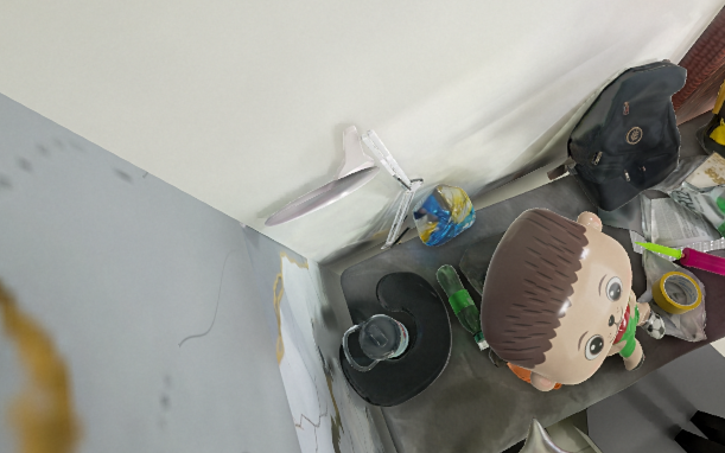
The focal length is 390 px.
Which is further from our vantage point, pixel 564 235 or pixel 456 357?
pixel 456 357

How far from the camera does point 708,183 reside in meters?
0.987

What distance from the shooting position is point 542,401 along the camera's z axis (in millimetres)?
1006

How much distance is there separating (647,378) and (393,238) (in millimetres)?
1182

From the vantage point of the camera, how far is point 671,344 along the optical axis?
0.975 m

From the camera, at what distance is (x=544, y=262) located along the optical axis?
727mm

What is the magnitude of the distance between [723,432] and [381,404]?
117.2 cm

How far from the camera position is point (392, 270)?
3.946 feet

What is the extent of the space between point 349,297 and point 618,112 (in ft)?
3.028

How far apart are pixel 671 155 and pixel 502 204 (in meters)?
0.506

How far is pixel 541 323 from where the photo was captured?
72.4 centimetres

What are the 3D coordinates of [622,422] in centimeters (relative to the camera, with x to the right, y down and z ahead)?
(100.6, 72.7, 145.7)

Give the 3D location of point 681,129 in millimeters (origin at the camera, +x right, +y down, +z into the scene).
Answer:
(1082, -324, 1111)

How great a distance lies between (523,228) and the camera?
0.782 m

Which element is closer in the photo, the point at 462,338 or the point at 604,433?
the point at 462,338

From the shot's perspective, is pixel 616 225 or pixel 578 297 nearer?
pixel 578 297

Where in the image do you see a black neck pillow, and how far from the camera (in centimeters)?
(395, 289), 109.1 centimeters

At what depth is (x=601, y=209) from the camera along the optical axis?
1.068 meters
